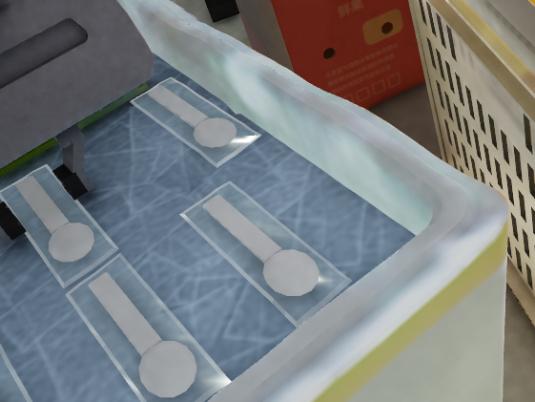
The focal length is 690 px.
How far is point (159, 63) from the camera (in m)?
0.530
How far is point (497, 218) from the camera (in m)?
0.323
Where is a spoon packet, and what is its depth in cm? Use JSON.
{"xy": [44, 223], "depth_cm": 41.4}
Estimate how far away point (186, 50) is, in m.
0.502
